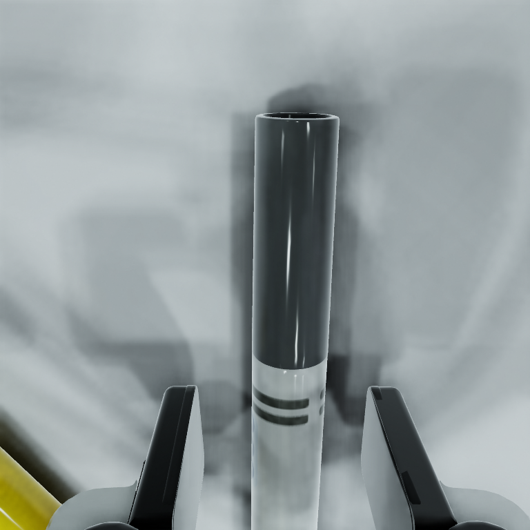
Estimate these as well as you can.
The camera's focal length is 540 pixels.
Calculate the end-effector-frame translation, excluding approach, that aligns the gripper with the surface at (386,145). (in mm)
right: 19, up: 57
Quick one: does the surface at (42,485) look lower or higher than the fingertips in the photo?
Lower
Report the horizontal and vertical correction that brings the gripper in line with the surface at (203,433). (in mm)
left: 18, down: 8
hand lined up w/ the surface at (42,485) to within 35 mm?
No
